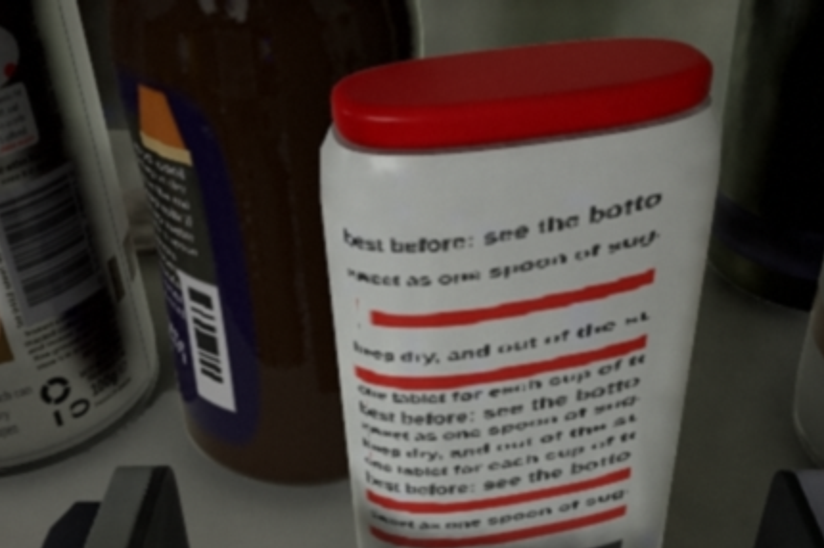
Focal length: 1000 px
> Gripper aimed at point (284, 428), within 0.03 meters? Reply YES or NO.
NO
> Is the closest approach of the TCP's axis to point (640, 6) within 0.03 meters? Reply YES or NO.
NO
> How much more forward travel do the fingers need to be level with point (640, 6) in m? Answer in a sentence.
Point (640, 6) lies ahead of the gripper tips, along the gripper axis, by 0.242 meters.
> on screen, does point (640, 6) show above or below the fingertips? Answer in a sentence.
Point (640, 6) appears above the fingertips in the image.
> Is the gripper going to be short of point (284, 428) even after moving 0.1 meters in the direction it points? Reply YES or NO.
NO
